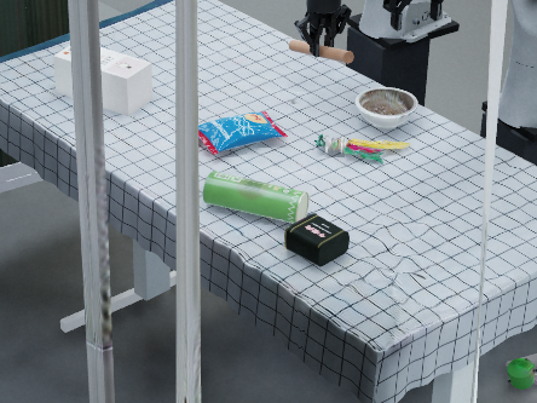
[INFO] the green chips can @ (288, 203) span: 0.2 m
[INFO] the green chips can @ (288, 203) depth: 3.2 m
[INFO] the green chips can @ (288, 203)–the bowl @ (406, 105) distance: 0.5 m
